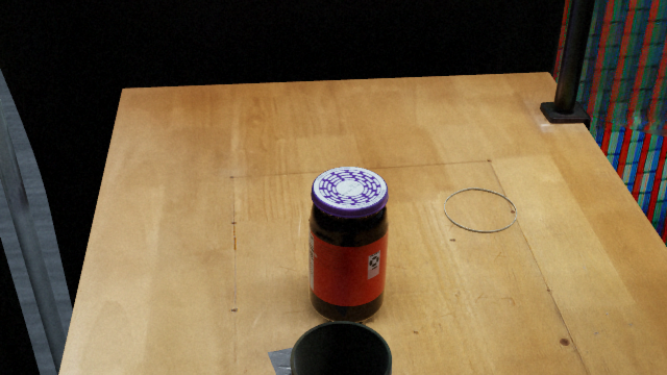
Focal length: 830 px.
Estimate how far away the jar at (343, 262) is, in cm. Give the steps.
Physical span ≈ 7.0 cm
Edge pixels: (308, 261), (386, 264)
Span in pixels = √((386 − 308)² + (264 − 261)²) = 78 px
Distance = focal length × physical span / span in pixels = 830 × 7.0 / 78 = 74.5 cm
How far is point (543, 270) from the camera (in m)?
0.831
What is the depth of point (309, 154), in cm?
100.2
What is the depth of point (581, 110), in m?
1.080
